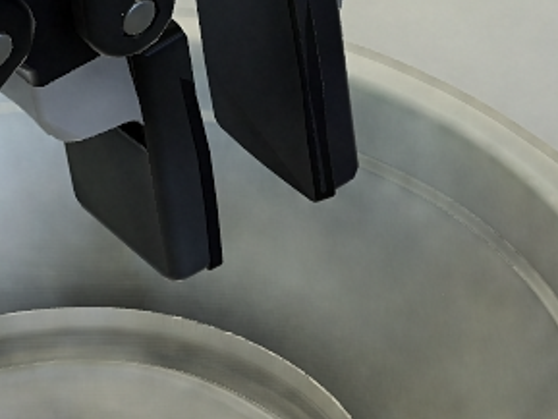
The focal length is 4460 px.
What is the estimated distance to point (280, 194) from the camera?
582mm

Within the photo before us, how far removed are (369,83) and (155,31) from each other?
0.09m

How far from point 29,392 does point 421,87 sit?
6.5cm

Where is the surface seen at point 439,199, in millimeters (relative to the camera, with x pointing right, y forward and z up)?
(20, 569, 1)

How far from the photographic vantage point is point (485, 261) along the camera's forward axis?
563 millimetres

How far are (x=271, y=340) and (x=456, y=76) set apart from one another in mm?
89

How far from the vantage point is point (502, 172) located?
561 mm

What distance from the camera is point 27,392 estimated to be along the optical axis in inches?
22.92

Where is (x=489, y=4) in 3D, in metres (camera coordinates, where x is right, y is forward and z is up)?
(0.032, 0.680, 0.031)

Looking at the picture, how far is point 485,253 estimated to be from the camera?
1.846ft

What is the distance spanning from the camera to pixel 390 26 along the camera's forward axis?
67.6cm

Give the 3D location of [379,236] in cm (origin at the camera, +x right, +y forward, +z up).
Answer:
(1.3, 57.6, -0.3)

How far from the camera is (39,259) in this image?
1.943ft

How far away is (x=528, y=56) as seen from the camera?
66.9cm

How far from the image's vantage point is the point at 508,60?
26.31 inches
